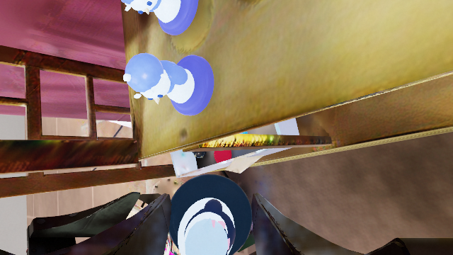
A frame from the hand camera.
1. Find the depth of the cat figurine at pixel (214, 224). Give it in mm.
Along the camera's viewing axis, the cat figurine at pixel (214, 224) is 112 millimetres out.
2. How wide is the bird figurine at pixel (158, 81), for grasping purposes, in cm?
In reality, the bird figurine at pixel (158, 81) is 3.0 centimetres wide.
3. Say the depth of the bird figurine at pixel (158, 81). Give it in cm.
Relative to the camera, the bird figurine at pixel (158, 81) sits at a depth of 18.0 centimetres.
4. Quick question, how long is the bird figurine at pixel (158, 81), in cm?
Based on the photo, the length of the bird figurine at pixel (158, 81) is estimated at 4.8 centimetres.
